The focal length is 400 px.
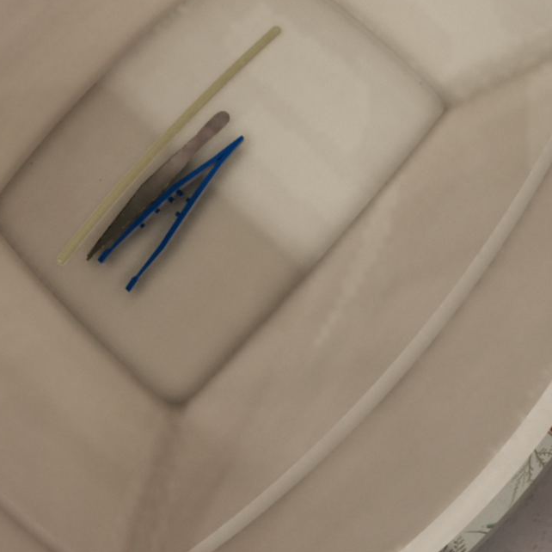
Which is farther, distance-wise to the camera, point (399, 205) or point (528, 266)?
point (399, 205)

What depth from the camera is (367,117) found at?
22.3 centimetres

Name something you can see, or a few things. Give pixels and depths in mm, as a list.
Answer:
- blue tweezers [220,160]: 208 mm
- pale yellow stirring rod [163,143]: 208 mm
- metal tweezers [222,119]: 213 mm

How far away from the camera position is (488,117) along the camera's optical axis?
0.161m

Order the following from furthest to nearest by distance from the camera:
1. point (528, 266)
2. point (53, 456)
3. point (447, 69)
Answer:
1. point (447, 69)
2. point (53, 456)
3. point (528, 266)

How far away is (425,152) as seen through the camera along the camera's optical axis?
20.7 centimetres

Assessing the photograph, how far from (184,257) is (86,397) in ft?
0.308

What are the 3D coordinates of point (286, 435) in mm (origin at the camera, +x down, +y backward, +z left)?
(50, -119, -4)

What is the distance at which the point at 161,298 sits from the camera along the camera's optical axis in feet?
0.720

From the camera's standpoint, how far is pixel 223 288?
0.730ft

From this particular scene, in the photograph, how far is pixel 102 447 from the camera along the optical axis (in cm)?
15.5

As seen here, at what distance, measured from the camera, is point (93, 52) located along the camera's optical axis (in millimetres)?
182

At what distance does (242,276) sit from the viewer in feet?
0.732

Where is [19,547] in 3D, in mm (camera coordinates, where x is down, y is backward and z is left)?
(90, -87, 79)

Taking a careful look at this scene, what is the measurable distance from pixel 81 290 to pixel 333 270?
0.144 m

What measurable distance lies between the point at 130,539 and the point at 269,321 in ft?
0.441

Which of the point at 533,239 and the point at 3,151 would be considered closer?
the point at 533,239

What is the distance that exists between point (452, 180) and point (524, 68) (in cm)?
8.4
